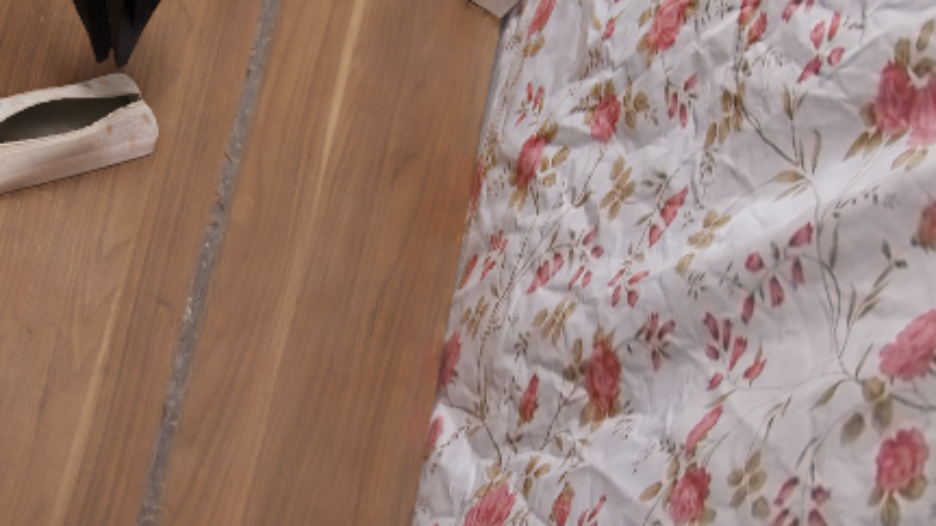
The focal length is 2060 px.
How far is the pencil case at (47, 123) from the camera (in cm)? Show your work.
Actual size ~ 8.8 cm
Opposite edges: (39, 89), (62, 180)
Size in pixels = sqrt((62 - 39)**2 + (180 - 89)**2) = 94 px
Depth = focal length * actual size / size in pixels = 2060 * 8.8 / 94 = 192.9 cm
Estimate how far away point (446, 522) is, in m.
1.95
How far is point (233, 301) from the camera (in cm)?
201.4
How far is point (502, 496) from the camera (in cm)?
187.2
